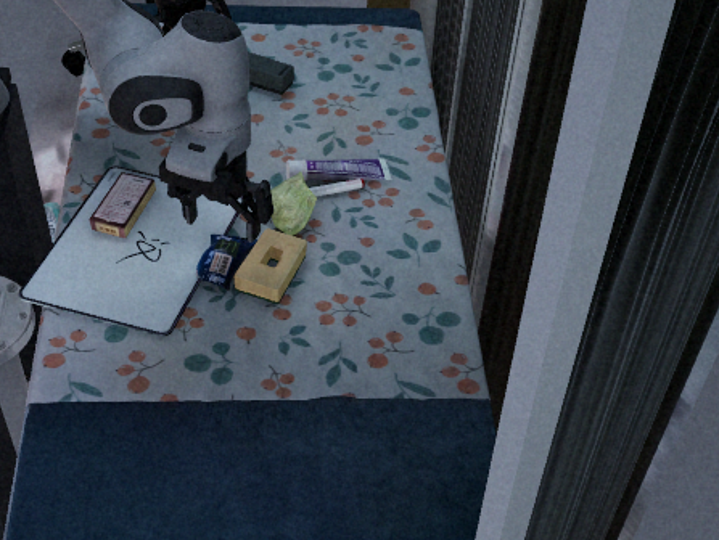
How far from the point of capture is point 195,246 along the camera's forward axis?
1.619 metres

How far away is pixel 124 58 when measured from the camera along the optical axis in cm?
128.9

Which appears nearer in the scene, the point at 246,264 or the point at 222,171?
the point at 222,171

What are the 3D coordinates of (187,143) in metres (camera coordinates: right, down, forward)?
(-0.215, -0.157, 1.361)

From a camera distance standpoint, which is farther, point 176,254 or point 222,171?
point 176,254

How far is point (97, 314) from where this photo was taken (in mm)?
1518

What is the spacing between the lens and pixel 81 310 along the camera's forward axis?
1521 mm

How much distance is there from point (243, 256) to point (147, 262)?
140mm

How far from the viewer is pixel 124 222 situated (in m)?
1.615

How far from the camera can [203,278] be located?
154.1 cm

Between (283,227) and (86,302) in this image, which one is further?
(283,227)

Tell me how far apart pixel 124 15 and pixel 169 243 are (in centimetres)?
39.4

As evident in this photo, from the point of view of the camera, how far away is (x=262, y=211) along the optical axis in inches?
57.64

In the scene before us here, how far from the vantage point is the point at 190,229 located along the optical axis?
5.397 feet

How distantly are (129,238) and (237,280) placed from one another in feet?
0.638

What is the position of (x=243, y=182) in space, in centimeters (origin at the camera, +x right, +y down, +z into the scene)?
(-15.4, -11.7, 144.8)

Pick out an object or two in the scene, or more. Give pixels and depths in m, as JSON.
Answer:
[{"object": "grey eraser", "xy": [261, 76], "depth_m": 1.875}, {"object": "yellow sponge", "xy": [259, 274], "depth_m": 1.549}]

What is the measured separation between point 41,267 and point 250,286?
0.999 ft
